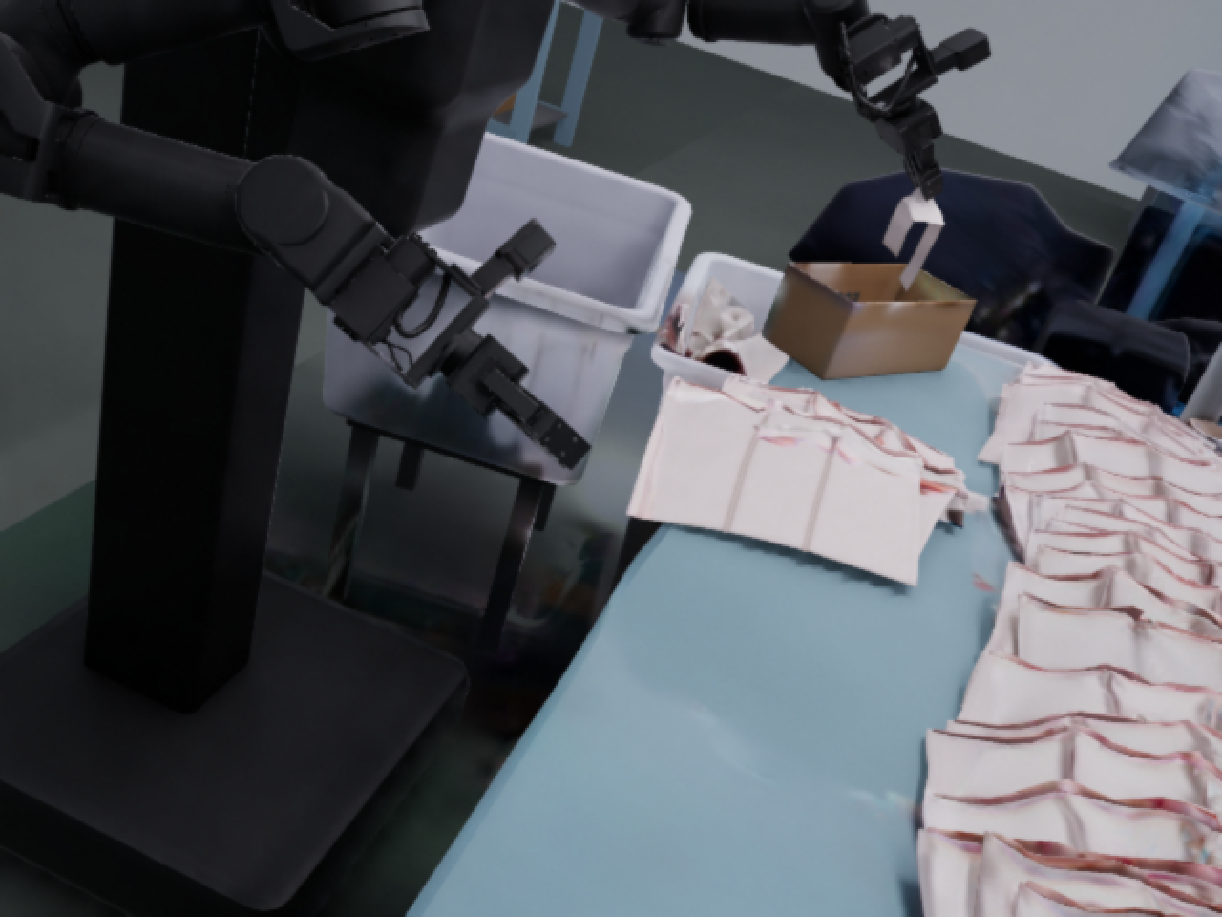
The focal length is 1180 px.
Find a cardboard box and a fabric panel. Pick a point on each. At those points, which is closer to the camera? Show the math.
Cardboard box: pixel (927, 327), depth ~ 165.4 cm
Fabric panel: pixel (707, 484), depth ~ 119.6 cm
Compare the depths: 119.6 < 165.4
Closer: fabric panel
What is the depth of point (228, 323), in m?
1.32
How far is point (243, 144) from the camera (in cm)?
122.8
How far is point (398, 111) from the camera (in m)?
1.12
